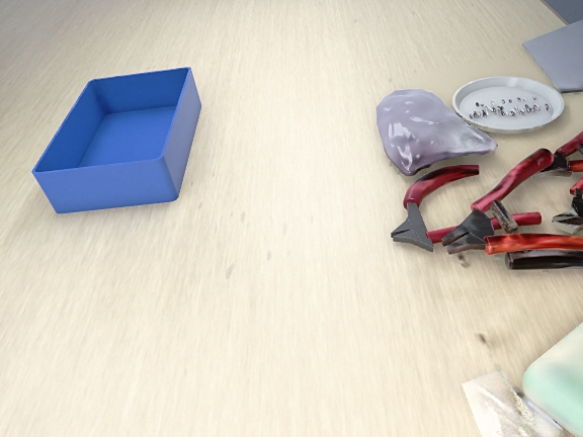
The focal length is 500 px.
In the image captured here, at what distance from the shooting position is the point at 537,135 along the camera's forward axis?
0.541 metres

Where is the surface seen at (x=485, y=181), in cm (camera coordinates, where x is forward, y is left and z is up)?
(49.7, -19.3, 3.7)

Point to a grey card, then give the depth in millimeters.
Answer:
(580, 67), 626 millimeters

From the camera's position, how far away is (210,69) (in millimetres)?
775

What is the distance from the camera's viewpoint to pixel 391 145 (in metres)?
0.541

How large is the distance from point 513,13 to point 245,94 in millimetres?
442

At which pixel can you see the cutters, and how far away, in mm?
(473, 236), 418 mm

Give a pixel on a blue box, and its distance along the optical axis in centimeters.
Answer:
(125, 123), 67.6 centimeters

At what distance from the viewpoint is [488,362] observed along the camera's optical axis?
354 millimetres

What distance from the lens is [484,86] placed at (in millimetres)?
622

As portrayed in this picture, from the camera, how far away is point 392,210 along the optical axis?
484 millimetres

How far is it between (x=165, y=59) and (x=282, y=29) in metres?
0.203

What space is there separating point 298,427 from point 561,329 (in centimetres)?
20.4

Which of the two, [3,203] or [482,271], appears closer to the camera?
[482,271]

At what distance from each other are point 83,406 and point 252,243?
195mm

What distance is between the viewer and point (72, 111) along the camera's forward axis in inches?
24.04

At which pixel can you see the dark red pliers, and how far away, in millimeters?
(419, 188), 482 millimeters

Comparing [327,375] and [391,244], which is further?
[391,244]

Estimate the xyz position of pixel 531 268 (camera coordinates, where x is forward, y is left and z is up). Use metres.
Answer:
(0.405, -0.195, -0.041)

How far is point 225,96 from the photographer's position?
70.2cm

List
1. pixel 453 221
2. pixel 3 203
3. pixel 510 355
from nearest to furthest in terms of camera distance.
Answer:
pixel 510 355 → pixel 453 221 → pixel 3 203
